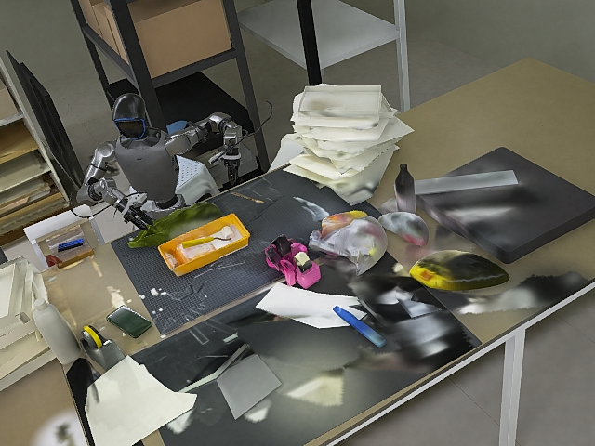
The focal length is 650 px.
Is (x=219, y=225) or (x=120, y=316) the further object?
(x=219, y=225)

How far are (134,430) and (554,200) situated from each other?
151.6 centimetres

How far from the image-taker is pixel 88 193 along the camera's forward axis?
7.790 feet

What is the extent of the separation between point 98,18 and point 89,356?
2447 mm

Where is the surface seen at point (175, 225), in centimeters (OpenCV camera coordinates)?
(-46.4, 0.9, 245.5)

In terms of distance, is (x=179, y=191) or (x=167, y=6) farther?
(x=167, y=6)

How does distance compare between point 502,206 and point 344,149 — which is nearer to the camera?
point 502,206

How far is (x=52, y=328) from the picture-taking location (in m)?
1.924

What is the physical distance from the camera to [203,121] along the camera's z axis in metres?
2.510

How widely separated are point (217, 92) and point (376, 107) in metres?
1.908

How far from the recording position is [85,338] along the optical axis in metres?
2.012

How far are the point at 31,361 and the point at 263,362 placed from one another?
2.433 feet

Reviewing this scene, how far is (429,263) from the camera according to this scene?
206.3cm

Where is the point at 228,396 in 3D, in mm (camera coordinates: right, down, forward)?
(-196, 490, 1829)

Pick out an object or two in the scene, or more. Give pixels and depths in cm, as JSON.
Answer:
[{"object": "dark grey square slab", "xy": [497, 206], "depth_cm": 219.6}, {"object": "large white offcut", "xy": [116, 413], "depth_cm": 184.4}, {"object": "clear plastic bag", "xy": [366, 230], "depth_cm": 220.1}, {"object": "white paper sheet", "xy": [281, 295], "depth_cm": 211.0}, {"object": "grey flat sheet", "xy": [244, 393], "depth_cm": 182.7}]

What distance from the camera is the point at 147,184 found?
2.535 meters

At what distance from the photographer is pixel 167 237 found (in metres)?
2.425

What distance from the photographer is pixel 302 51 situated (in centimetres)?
383.3
